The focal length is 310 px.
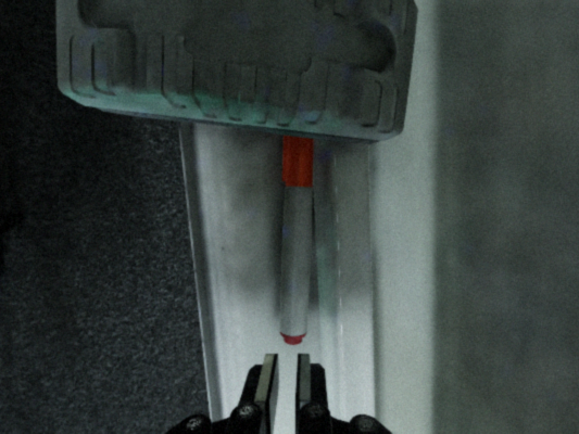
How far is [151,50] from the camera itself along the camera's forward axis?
4.12 inches

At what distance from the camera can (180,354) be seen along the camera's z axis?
0.843m

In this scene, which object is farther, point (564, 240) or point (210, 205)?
point (564, 240)

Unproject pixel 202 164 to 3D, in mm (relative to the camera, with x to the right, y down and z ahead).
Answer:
(-47, -29, 172)

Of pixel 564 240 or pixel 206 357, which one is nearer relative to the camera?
pixel 206 357

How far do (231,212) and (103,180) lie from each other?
68.7 centimetres

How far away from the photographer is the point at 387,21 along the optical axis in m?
0.114

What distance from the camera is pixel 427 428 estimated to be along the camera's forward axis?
0.571 metres

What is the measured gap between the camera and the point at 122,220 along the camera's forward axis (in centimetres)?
76.2

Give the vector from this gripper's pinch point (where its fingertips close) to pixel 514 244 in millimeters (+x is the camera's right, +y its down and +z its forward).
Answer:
(284, -46, 212)

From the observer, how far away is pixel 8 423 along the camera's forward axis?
74.0 cm

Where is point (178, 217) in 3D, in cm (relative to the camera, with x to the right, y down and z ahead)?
(-27.5, 0.1, 80.0)

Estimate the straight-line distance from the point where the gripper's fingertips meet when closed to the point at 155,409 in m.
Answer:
0.870

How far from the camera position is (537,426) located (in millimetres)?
371

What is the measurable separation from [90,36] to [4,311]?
2.823ft

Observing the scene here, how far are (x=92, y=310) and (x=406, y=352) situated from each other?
715 millimetres

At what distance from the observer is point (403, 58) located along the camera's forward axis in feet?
0.408

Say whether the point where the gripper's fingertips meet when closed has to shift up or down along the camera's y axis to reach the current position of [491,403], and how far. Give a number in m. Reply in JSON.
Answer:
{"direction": "down", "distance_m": 0.187}

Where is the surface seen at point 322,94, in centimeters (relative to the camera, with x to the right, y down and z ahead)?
(1.2, -4.4, 11.2)

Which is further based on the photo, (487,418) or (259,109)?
(487,418)

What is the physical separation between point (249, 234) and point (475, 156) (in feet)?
1.231

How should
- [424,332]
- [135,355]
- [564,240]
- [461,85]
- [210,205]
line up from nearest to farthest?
[210,205]
[564,240]
[461,85]
[424,332]
[135,355]

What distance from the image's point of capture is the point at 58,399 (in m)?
0.765

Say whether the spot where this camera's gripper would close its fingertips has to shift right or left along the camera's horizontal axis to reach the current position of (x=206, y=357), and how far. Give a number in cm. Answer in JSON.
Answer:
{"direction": "left", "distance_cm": 4.5}

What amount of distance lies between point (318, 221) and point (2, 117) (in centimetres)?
79.5

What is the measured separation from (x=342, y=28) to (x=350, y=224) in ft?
0.322

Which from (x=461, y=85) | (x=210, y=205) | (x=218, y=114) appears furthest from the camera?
(x=461, y=85)
